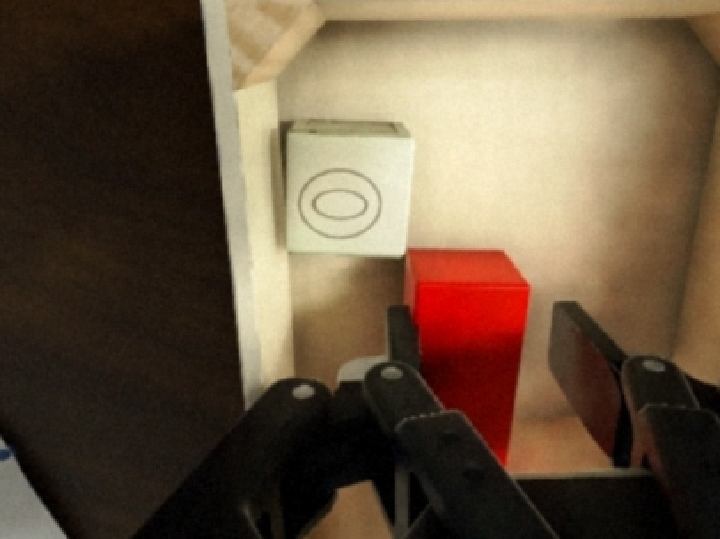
Any idea how wide the wooden block seen at (373, 183) is? 0.029 metres
How far does the camera sit from the wooden block seen at (373, 183)? 0.137 metres
